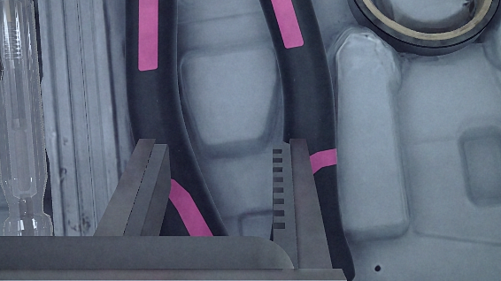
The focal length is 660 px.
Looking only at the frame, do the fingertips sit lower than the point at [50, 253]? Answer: no
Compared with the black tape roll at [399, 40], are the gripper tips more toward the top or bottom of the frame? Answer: bottom
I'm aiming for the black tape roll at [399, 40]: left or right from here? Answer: right
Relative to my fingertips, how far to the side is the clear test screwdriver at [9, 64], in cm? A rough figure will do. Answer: 6 centimetres left
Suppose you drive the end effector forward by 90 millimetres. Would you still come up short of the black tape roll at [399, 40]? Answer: no
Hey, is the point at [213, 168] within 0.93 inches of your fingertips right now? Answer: no
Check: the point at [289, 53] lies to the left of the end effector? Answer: no
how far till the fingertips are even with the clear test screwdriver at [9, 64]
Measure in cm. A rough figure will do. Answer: about 4 centimetres
